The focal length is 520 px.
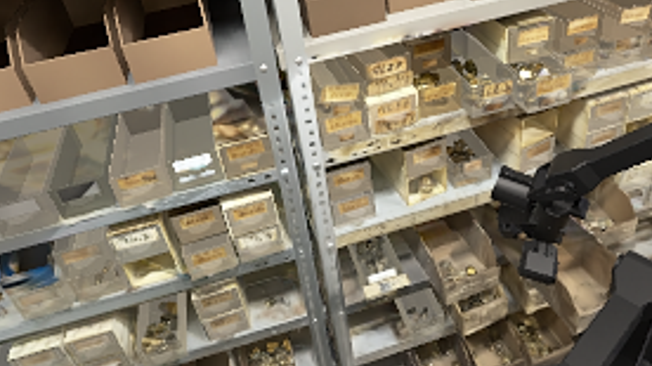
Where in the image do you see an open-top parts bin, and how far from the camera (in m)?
(433, 249), 1.234 m

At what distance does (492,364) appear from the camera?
1.441 meters

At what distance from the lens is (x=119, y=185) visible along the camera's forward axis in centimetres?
83.3

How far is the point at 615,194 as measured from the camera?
1183mm

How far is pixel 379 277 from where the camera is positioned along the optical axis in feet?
3.686

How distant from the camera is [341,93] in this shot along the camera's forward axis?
832 millimetres

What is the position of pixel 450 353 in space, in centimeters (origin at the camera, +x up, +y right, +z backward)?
(-44.3, 34.0, -148.3)

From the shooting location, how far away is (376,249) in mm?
1241

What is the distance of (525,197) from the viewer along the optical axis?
2.842ft

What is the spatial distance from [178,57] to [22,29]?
0.223 m

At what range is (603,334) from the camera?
0.701 meters

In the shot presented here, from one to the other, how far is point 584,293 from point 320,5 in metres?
0.810

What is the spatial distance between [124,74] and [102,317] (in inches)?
20.62

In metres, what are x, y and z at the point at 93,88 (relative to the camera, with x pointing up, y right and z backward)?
(0.144, -0.338, -0.749)
